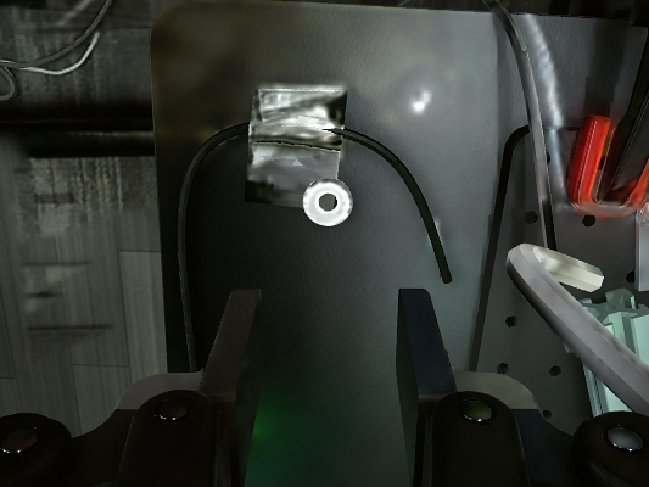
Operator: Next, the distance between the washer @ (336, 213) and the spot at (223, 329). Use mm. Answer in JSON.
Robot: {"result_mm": 160}
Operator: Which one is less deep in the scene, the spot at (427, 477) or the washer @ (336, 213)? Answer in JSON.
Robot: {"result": "spot at (427, 477)"}
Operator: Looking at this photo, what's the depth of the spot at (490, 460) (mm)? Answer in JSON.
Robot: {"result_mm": 72}
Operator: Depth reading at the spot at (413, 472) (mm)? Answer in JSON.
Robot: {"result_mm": 96}
